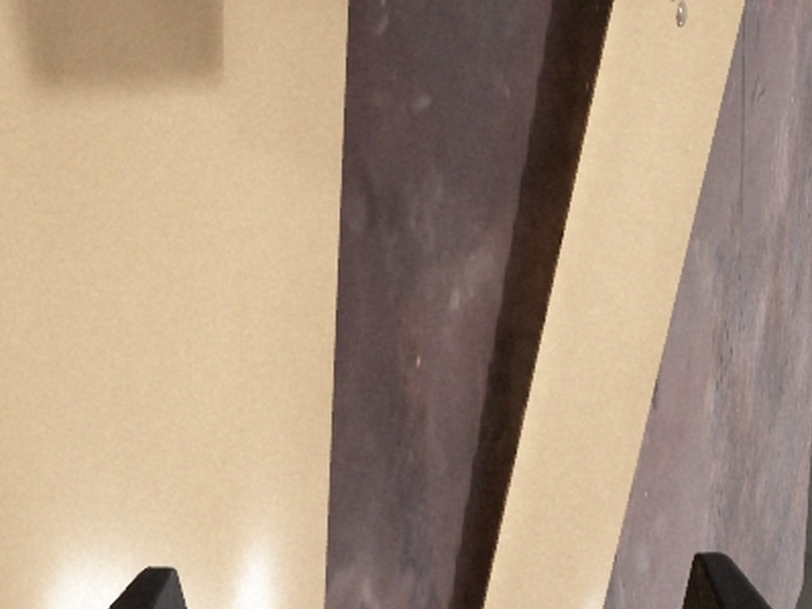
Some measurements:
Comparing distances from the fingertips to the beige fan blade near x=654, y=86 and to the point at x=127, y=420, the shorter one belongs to the point at x=127, y=420.
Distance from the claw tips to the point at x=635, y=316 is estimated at 323 mm.
